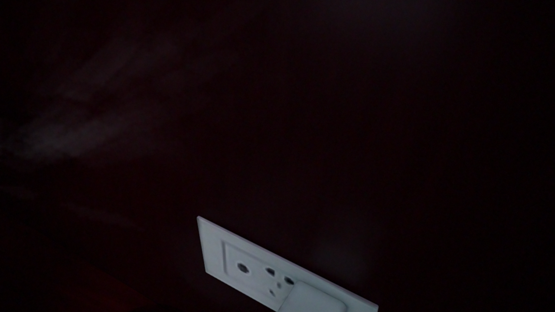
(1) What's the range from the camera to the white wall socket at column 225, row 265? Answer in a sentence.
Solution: The estimated depth of the white wall socket at column 225, row 265 from the camera is 38.4 cm.
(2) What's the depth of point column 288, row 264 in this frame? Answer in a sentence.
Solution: Point column 288, row 264 lies at roughly 33.5 cm from the camera.
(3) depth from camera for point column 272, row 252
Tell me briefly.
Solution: Point column 272, row 252 is at a depth of 34.1 cm.
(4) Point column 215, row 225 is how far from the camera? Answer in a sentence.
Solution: Point column 215, row 225 lies at roughly 35.8 cm from the camera.
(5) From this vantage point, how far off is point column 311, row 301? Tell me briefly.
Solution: The depth of point column 311, row 301 is 32.4 cm.
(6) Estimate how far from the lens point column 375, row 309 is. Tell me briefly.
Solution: Point column 375, row 309 sits 31.1 cm from the camera.
